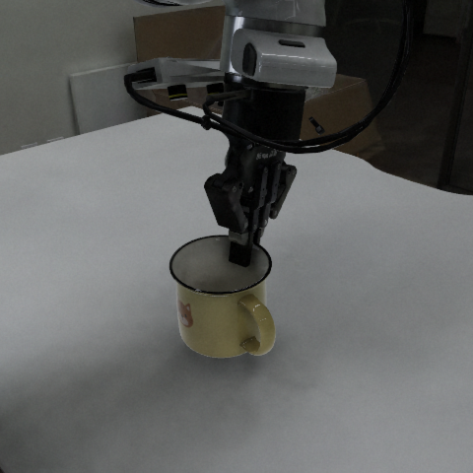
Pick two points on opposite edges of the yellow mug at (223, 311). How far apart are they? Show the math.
Real size ≈ 12.1 cm
Endpoints: (218, 234), (226, 357)
Size in the image = √((226 - 218)² + (357 - 234)²) = 123 px
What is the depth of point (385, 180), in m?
1.005
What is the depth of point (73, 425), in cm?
52.6
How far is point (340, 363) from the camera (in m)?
0.597
